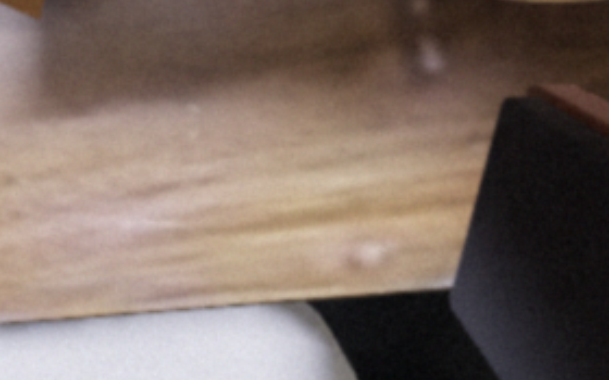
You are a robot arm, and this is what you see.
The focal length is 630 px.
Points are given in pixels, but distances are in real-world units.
Checking: how far is point (64, 294) from point (14, 57)?
=> 4.6 centimeters
In this picture, how far from the camera is point (510, 127)?
=> 6.6 centimeters
What distance is point (64, 294) from the camera at?
=> 11.3 centimeters
Along the viewing direction, how far away is point (14, 57)?
=> 9.2 centimeters
So how far away from us is point (446, 203) in this picture?
=> 10.2 centimeters
Give the depth of point (162, 242) relative to the camera.
=> 10.7 centimeters
camera to point (225, 255) distance pls
=> 10.8 centimeters
Point (346, 100) to point (225, 255), how far?
=> 3.3 centimeters
